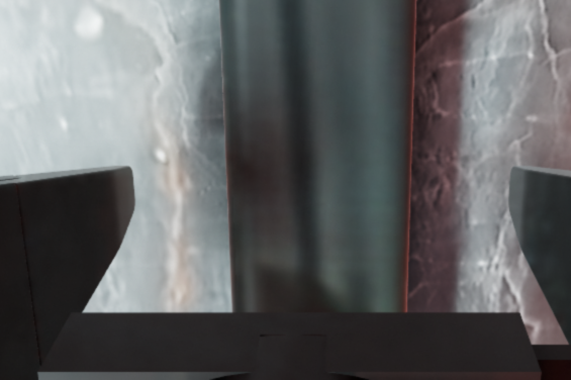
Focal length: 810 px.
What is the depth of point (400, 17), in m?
0.168
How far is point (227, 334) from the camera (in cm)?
8.3
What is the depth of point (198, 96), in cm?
20.3
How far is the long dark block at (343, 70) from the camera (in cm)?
17.3
